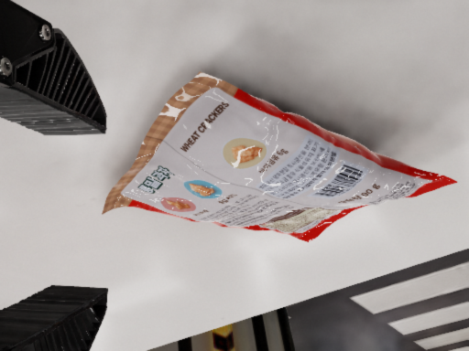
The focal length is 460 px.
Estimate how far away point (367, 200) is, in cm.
32.2
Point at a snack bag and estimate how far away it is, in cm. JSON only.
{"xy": [259, 151], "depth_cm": 27.1}
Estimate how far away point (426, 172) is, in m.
0.321
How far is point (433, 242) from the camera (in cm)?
54.1
